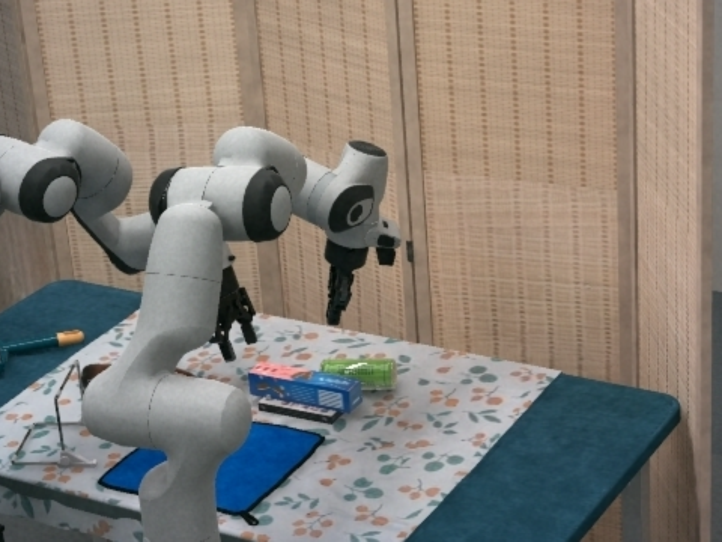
Range to the spot at pixel [534, 508]? (in meters) Roughly is fine. -> 3.1
How far are the spot at pixel [84, 191] and the spot at pixel [414, 104] from each other? (in meters) Roughly is fine. -> 0.8
Measure the spot at pixel [118, 449] to the silver wire stand at [75, 458], straight line. (in meters) Roughly is fine. -> 0.1
Is the spot at pixel [420, 237] or is the silver wire stand at [75, 458] the farther one from the camera? -> spot at pixel [420, 237]
Camera-to-spot at pixel [84, 191] range? (in meters) Roughly is fine. -> 3.1
What's the z-distance of the spot at pixel [414, 104] from the camera? (in meters) Roughly is fine. -> 3.7
